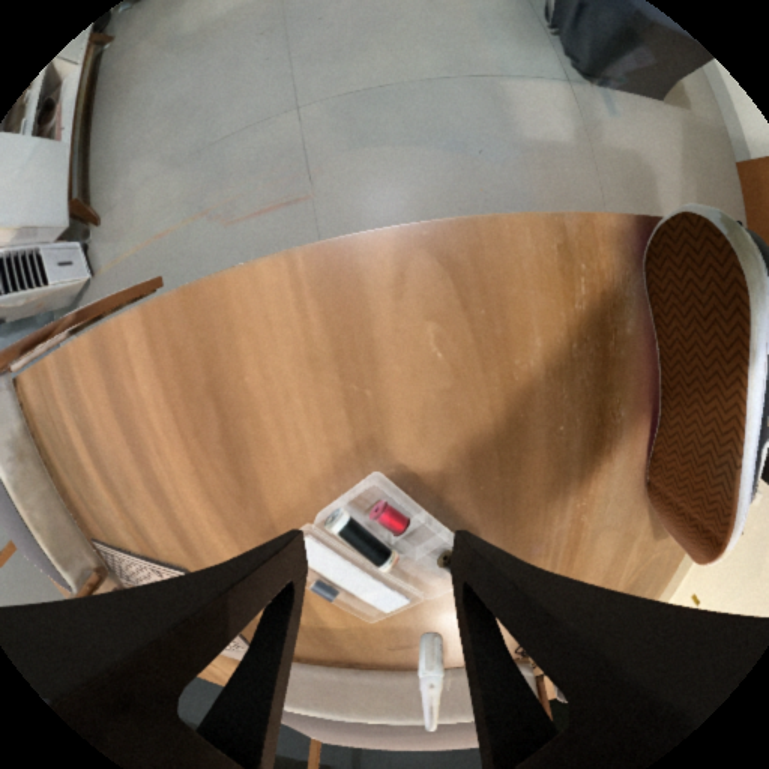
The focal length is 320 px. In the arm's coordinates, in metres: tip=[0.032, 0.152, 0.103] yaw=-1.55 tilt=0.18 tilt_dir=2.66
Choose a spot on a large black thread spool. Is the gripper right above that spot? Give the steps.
Large black thread spool: pixel (362, 538)
Spot straight below the gripper: (400, 393)
Offset right in the image ≈ -0.023 m
Offset up in the image ≈ -0.106 m
Image right, in the arm's axes = (cos(yaw), sin(yaw)) = (cos(-1.55), sin(-1.55)) = (0.021, -1.000)
Image up, in the arm's axes = (-sin(yaw), cos(yaw)) = (1.000, 0.021)
Move = offset right × image right + offset up × image up = -0.023 × (0.021, -1.000) + (-0.106) × (1.000, 0.021) = (-0.106, 0.021) m
New position = tip + move = (0.032, 0.152) + (-0.106, 0.021) = (-0.074, 0.173) m
Distance to move = √((-0.106)² + 0.021²) = 0.108 m
Lined up (within 0.02 m)? 0.108 ≥ 0.02, so no
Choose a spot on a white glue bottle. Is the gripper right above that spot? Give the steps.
White glue bottle: pixel (427, 664)
Spot straight below the gripper: (400, 393)
Offset right in the image ≈ 0.039 m
Offset up in the image ≈ -0.281 m
Image right, in the arm's axes = (cos(yaw), sin(yaw)) = (cos(-1.55), sin(-1.55)) = (0.021, -1.000)
Image up, in the arm's axes = (-sin(yaw), cos(yaw)) = (1.000, 0.021)
Move = offset right × image right + offset up × image up = 0.039 × (0.021, -1.000) + (-0.281) × (1.000, 0.021) = (-0.280, -0.045) m
New position = tip + move = (0.032, 0.152) + (-0.280, -0.045) = (-0.248, 0.107) m
Distance to move = √((-0.280)² + (-0.045)²) = 0.284 m
Lined up (within 0.02 m)? 0.284 ≥ 0.02, so no
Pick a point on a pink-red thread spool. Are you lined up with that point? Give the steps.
Pink-red thread spool: pixel (389, 514)
Spot straight below the gripper: (400, 393)
Offset right in the image ≈ -0.005 m
Offset up in the image ≈ -0.082 m
Image right, in the arm's axes = (cos(yaw), sin(yaw)) = (cos(-1.55), sin(-1.55)) = (0.021, -1.000)
Image up, in the arm's axes = (-sin(yaw), cos(yaw)) = (1.000, 0.021)
Move = offset right × image right + offset up × image up = -0.005 × (0.021, -1.000) + (-0.082) × (1.000, 0.021) = (-0.082, 0.003) m
New position = tip + move = (0.032, 0.152) + (-0.082, 0.003) = (-0.050, 0.155) m
Distance to move = √((-0.082)² + 0.003²) = 0.082 m
Lined up (within 0.02 m)? 0.082 ≥ 0.02, so no
